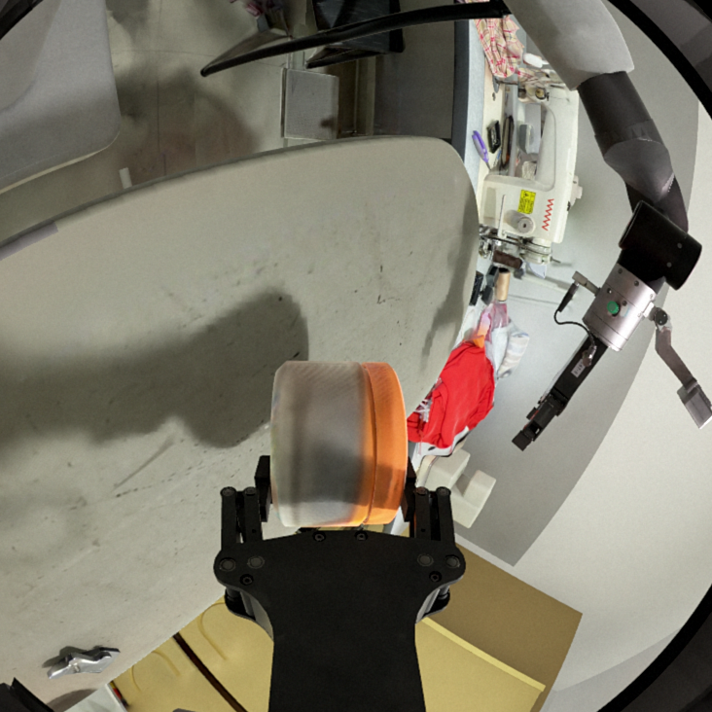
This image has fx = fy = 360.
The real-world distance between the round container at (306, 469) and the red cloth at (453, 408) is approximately 86.2 cm.
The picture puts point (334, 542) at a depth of 12.1 cm.
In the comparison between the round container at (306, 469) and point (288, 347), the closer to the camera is the round container at (306, 469).
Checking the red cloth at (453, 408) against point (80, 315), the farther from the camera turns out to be the red cloth at (453, 408).
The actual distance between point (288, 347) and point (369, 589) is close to 17.3 cm.
